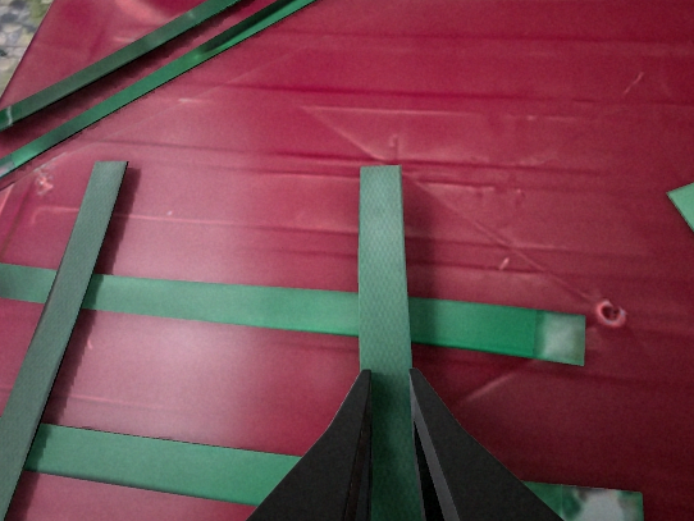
What is the direct line distance between pixel (204, 305) and the green strip @ (94, 228)? [inches] Tell me briefly.

Straight line: 2.5 inches.

How far is pixel (387, 338) away from pixel (195, 489)? [inches] Tell me briefly.

About 3.5 inches.

Between pixel (195, 489) and the green strip @ (94, 228), which is further from where the shot was taken? Answer in a sentence.

The green strip @ (94, 228) is more distant.

Between pixel (204, 305) and pixel (387, 338), which is at greater depth? Answer in a sentence.

I think pixel (204, 305).

Between pixel (149, 295) and pixel (287, 464), what's closest to the camera? Answer in a sentence.

Pixel (287, 464) is closest.

From the camera, how far is pixel (208, 301)? [inches] Tell me briefly.

Looks like 5.2 inches.

Estimate how far from the lens pixel (21, 457) is. [inches] Tell me briefly.

Roughly 4.9 inches from the viewpoint.

